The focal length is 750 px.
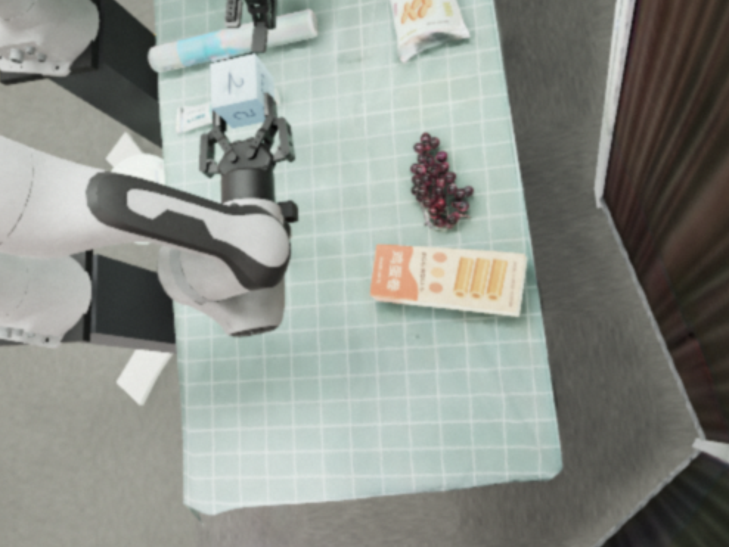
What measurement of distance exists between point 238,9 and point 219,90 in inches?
4.43

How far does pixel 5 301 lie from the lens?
44.61 inches

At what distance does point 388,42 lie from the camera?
123.9 cm

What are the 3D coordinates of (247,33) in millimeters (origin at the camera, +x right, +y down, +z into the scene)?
(-196, -400, 1260)

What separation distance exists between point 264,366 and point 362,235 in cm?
26.3

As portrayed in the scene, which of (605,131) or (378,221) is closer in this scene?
(378,221)

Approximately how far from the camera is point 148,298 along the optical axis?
147.5cm

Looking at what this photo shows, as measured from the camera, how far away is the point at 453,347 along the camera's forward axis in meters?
1.13

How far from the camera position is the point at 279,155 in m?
1.04

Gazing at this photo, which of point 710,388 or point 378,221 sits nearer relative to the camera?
point 378,221

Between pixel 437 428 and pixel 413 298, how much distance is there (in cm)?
19.9

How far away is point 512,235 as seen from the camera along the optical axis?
1135 mm

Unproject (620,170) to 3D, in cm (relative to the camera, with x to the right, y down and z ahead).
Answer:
(47.2, -19.0, 140.0)

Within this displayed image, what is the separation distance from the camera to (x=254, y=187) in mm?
1013

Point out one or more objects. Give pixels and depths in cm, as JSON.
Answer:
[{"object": "biscuit box", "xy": [415, 274], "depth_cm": 110.7}, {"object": "blue numbered cube", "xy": [233, 98], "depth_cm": 105.1}]

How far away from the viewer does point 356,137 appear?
1.23 metres

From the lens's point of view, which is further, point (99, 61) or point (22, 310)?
point (99, 61)

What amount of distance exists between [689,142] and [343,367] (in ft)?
1.91
